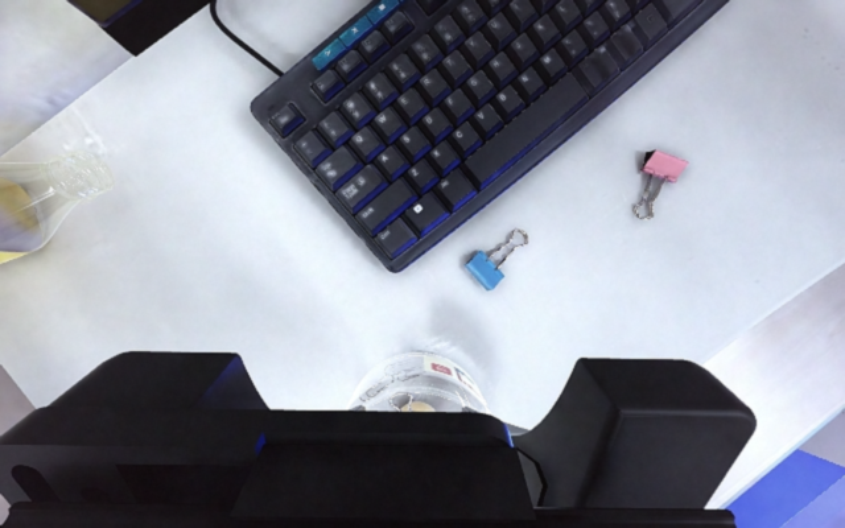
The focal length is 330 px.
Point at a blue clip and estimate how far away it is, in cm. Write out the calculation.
Position in the image: (481, 269)
Edges: (476, 279), (524, 231)
Span in the image = sqrt((524 - 476)^2 + (279 - 231)^2) = 68 px
Physical span ≈ 5.0 cm
Distance from the camera = focal length * physical span / span in the image = 330 * 5.0 / 68 = 24.3 cm
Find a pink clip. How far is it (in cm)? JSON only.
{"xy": [666, 168], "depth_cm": 23.6}
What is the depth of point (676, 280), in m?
0.243
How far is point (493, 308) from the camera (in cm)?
24.1
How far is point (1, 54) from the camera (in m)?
0.206
